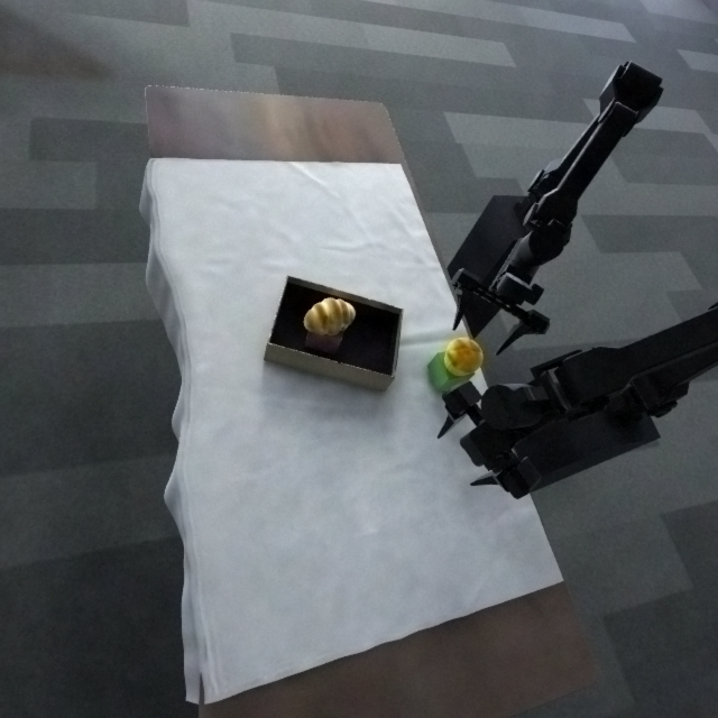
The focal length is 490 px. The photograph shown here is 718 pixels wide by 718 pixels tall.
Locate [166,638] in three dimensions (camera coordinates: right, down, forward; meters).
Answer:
(-0.511, 0.744, 1.311)

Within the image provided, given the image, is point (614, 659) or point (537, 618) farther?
point (614, 659)

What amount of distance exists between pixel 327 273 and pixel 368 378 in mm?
273

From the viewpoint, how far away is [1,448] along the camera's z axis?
4.672 feet

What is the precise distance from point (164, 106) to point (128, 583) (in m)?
1.237

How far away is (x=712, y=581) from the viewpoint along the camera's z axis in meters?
1.791

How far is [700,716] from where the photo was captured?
1.559 meters

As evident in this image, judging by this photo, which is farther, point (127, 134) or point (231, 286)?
point (127, 134)

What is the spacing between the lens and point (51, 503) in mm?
1390

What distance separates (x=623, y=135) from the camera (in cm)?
79.7

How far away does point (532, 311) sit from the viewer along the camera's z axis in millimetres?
869

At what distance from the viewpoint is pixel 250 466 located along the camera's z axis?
0.822 meters

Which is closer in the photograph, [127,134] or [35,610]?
[35,610]

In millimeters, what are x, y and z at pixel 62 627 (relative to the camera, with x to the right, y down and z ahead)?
(-763, 691, 1267)

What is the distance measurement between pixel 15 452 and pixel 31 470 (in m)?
0.075

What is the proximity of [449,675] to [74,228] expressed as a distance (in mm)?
1865

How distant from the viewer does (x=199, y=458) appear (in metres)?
0.808
